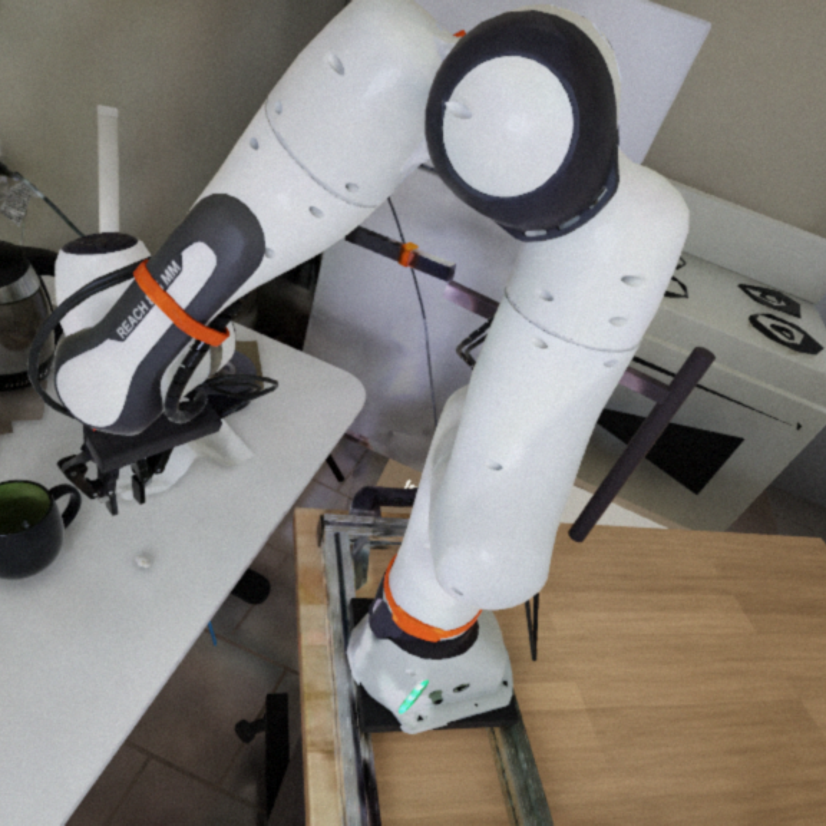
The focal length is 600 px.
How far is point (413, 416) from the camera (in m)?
2.070
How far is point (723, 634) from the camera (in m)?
1.029
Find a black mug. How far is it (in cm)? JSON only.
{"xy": [2, 525], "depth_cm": 80.0}
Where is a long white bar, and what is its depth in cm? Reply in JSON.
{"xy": [112, 159], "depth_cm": 107.4}
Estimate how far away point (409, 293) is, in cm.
182.5
